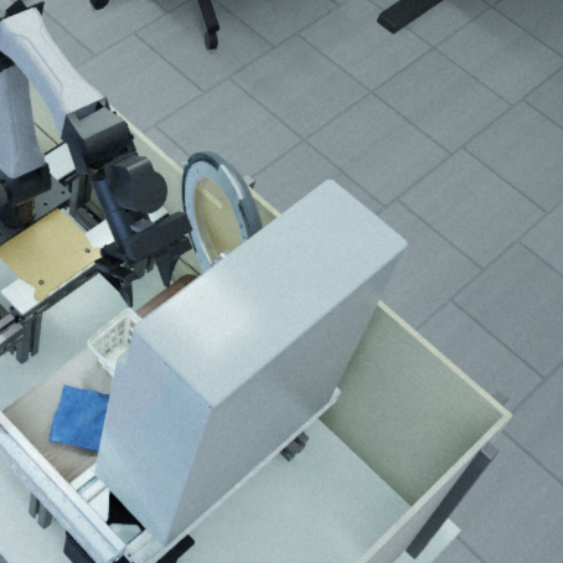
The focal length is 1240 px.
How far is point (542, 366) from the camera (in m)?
3.134
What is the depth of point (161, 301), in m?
2.107
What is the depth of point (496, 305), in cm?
323.8
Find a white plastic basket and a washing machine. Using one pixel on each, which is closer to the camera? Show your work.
White plastic basket: pixel (110, 356), depth ≈ 202.9 cm
Washing machine: pixel (293, 287), depth ≈ 157.0 cm
Compare the depths: 157.0 < 202.9
Answer: washing machine
